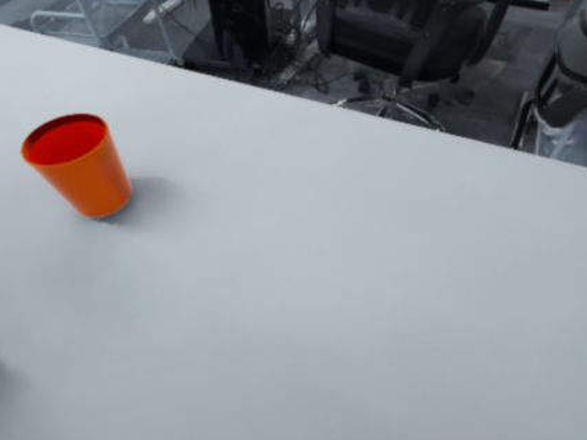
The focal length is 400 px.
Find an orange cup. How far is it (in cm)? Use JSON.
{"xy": [67, 156], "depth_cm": 37.8}
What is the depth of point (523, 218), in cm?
38.1
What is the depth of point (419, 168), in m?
0.425
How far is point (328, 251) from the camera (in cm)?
35.6
